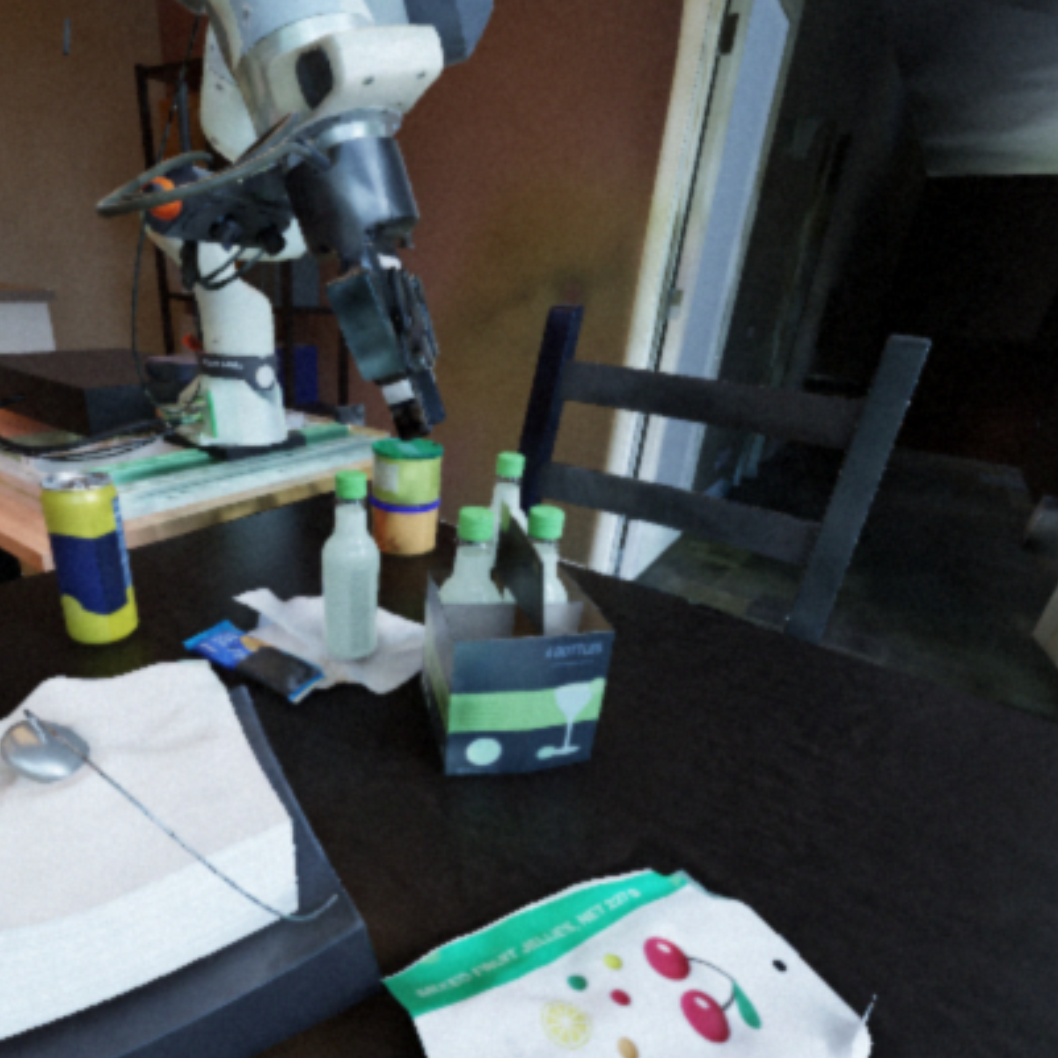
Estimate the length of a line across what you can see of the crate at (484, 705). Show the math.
True span ≈ 17.0 cm
Edges: (509, 772), (525, 533)
Span in pixels = √((525 − 509)² + (772 − 533)²) = 240 px
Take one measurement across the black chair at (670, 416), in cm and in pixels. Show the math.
True span ≈ 40.4 cm
Edges: (536, 366), (874, 493)
Span in pixels = √((874 − 536)² + (493 − 366)²) = 361 px
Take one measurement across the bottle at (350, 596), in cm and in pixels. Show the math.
True span ≈ 14.4 cm
Edges: (350, 498), (350, 659)
Span in pixels = 659 − 498 = 161 px
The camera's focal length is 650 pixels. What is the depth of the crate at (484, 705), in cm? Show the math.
Depth = focal length × true span ÷ span in pixels = 650 × 17.0 ÷ 240 = 46.0 cm
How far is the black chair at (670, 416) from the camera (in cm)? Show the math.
Depth = focal length × true span ÷ span in pixels = 650 × 40.4 ÷ 361 = 72.7 cm
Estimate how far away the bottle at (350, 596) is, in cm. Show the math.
Depth = focal length × true span ÷ span in pixels = 650 × 14.4 ÷ 161 = 58.1 cm
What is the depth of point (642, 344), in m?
2.07
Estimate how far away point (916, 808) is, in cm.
45.6
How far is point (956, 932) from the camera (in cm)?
36.7
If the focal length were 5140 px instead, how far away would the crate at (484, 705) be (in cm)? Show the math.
Depth = focal length × true span ÷ span in pixels = 5140 × 17.0 ÷ 240 = 364.1 cm
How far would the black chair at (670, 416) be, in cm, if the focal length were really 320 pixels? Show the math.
Depth = focal length × true span ÷ span in pixels = 320 × 40.4 ÷ 361 = 35.8 cm
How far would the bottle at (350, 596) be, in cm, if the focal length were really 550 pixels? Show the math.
Depth = focal length × true span ÷ span in pixels = 550 × 14.4 ÷ 161 = 49.2 cm
